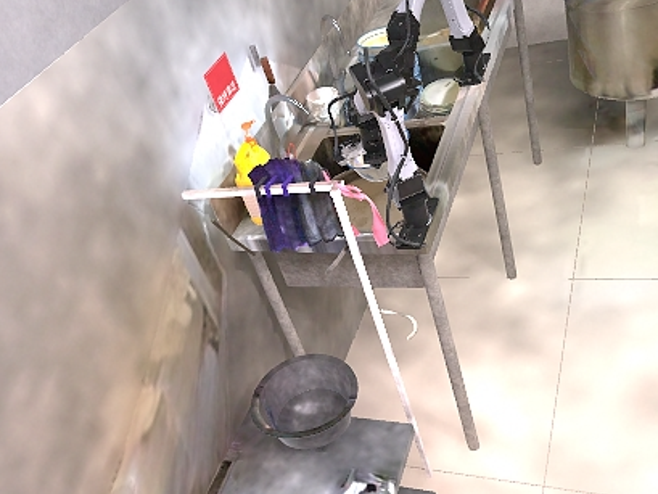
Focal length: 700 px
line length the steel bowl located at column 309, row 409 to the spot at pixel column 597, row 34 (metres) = 1.93
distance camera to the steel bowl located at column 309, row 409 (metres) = 2.03
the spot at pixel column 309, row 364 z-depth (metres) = 2.01
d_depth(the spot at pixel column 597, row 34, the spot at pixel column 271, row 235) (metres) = 1.07
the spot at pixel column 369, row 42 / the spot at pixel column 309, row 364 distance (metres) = 1.25
